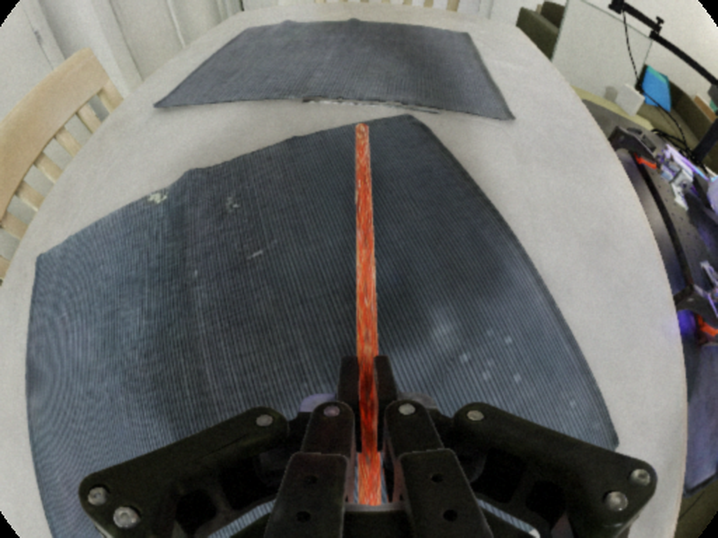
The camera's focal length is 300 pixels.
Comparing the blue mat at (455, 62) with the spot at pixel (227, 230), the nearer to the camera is the spot at pixel (227, 230).
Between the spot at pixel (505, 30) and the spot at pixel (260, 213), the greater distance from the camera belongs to the spot at pixel (505, 30).
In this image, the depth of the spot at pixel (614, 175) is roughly 238 mm.
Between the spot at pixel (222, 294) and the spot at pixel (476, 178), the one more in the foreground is the spot at pixel (222, 294).
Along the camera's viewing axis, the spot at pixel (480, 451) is 64 mm out.
